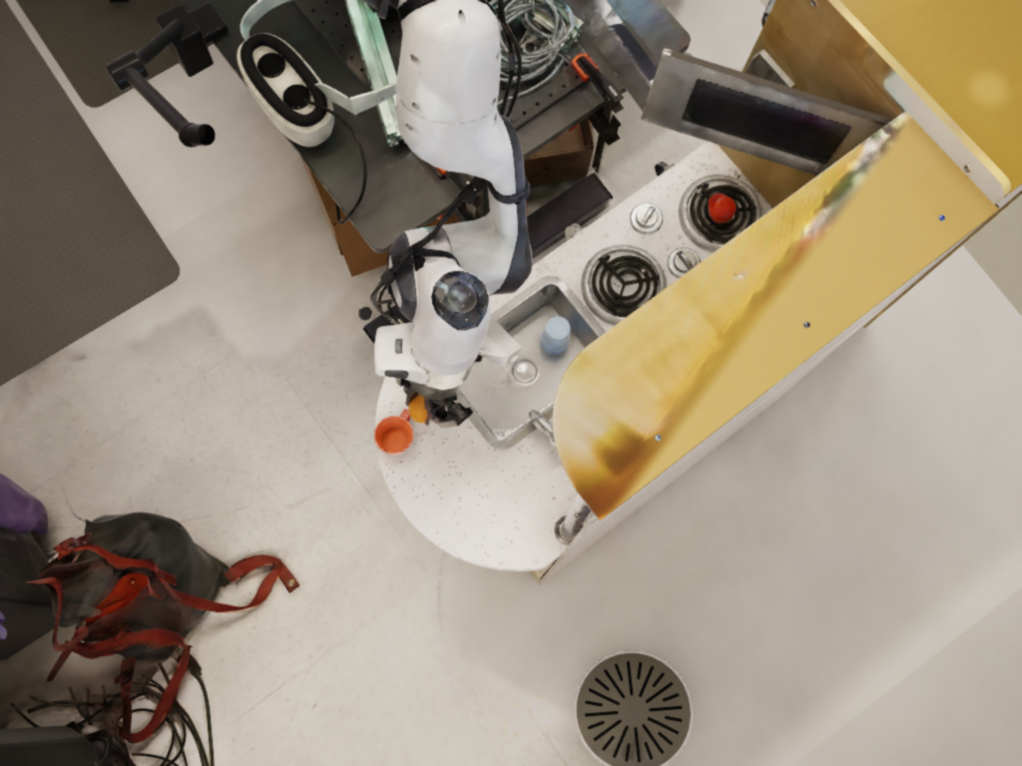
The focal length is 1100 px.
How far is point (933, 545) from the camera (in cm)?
222.0
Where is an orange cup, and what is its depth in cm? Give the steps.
Position in the image: (396, 428)
Edge pixels: (375, 443), (412, 427)
Size in the image = sqrt((412 - 375)^2 + (443 - 427)^2) = 40 px
Physical size: about 5.8 cm
Distance = focal length * physical size / size in the image = 1100 * 5.8 / 40 = 159.5 cm
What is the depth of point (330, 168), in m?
1.61
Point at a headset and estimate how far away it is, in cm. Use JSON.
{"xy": [284, 83], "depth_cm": 156.9}
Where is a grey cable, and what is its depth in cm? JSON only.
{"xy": [561, 22], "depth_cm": 161.7}
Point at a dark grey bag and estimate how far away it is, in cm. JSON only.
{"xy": [150, 574], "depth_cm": 186.5}
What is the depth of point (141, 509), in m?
2.17
